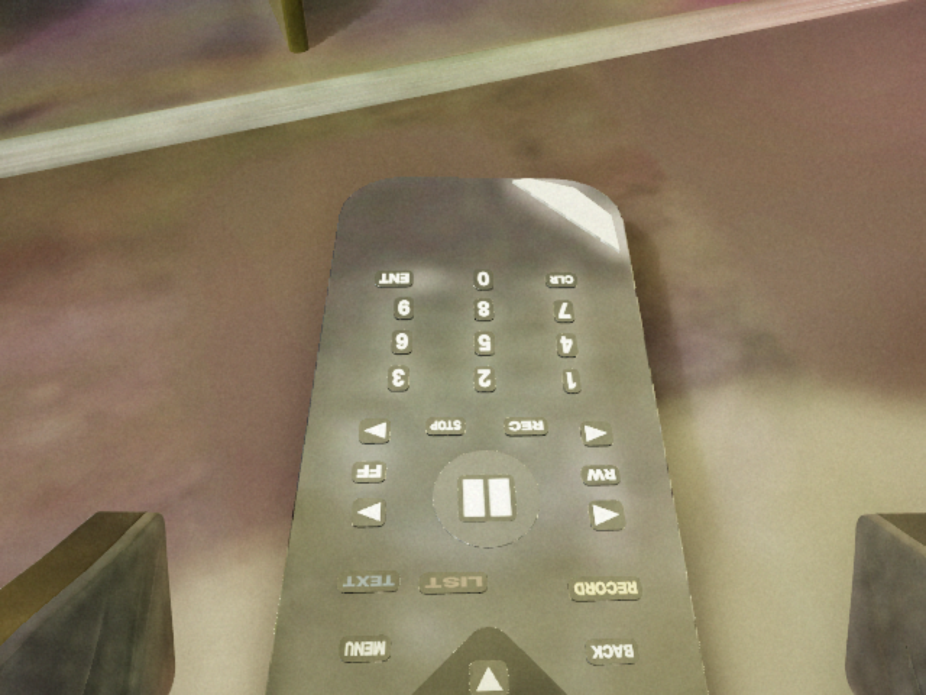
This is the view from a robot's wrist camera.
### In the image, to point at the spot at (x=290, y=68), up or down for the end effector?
Up.

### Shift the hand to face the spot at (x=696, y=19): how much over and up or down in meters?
0.066 m to the right, then 0.102 m up.

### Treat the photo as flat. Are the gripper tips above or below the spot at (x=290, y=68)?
Below.

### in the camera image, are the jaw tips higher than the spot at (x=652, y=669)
Yes.

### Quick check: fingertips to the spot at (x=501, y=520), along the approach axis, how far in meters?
About 0.012 m.

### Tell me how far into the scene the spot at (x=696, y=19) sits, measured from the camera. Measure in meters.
About 0.240 m.

